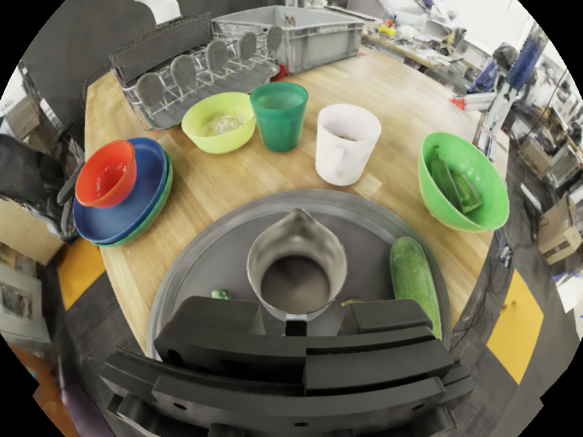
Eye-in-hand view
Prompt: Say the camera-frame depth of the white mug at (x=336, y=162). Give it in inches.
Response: 8.0 inches.

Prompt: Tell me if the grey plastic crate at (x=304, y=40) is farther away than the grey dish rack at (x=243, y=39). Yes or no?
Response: Yes.

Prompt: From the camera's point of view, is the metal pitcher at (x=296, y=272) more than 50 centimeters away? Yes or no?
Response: No.

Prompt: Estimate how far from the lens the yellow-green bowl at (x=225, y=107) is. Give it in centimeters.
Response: 32.9 centimeters.

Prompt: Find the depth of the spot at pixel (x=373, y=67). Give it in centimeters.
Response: 47.0 centimeters.

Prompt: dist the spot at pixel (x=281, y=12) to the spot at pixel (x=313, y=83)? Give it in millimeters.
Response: 491 millimeters.

